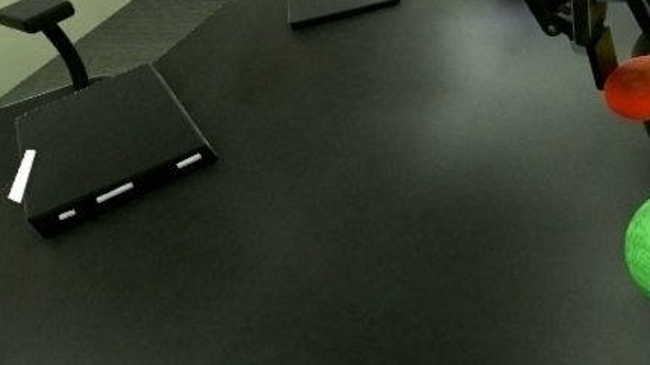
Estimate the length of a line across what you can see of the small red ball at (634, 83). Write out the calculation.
True size ≈ 3.9 cm
Opposite edges: (626, 60), (647, 119)
Size in the image = √((647 − 626)² + (119 − 60)²) = 63 px
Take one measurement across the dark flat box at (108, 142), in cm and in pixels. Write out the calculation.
True size ≈ 16.9 cm
Opposite edges: (27, 180), (184, 109)
Size in the image = √((184 − 27)² + (180 − 109)²) = 172 px
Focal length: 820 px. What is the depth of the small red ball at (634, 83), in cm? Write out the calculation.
Distance = focal length × true size ÷ size in the image = 820 × 3.9 ÷ 63 = 50.8 cm
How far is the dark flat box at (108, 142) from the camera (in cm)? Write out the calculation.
Distance = focal length × true size ÷ size in the image = 820 × 16.9 ÷ 172 = 80.6 cm
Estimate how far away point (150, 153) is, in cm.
81.2
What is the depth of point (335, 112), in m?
0.835
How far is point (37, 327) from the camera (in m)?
0.670
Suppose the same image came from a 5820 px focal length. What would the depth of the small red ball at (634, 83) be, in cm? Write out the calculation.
Distance = focal length × true size ÷ size in the image = 5820 × 3.9 ÷ 63 = 360.3 cm
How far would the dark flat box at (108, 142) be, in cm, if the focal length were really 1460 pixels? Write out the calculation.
Distance = focal length × true size ÷ size in the image = 1460 × 16.9 ÷ 172 = 143.5 cm
